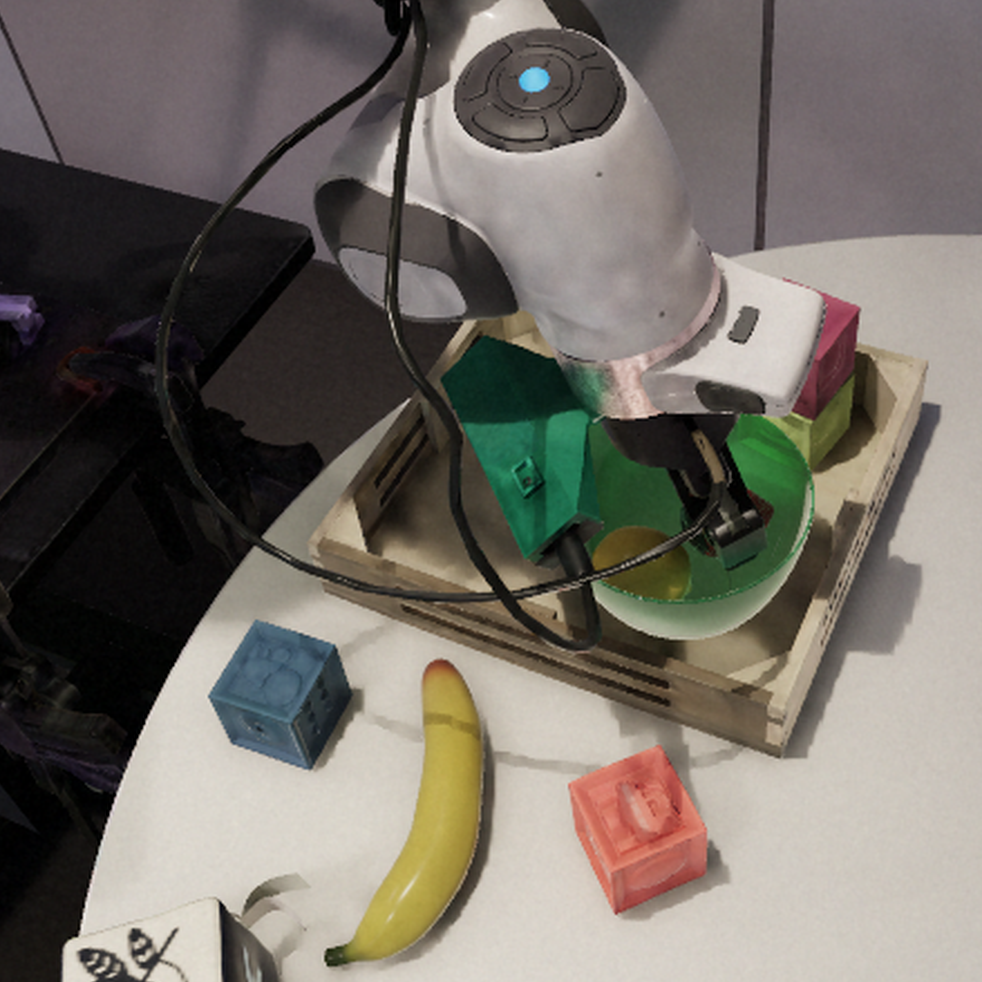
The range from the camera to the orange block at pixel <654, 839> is 68.6 cm.
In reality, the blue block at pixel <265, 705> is 7.4 cm wide.
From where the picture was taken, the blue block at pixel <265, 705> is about 75.9 cm away.
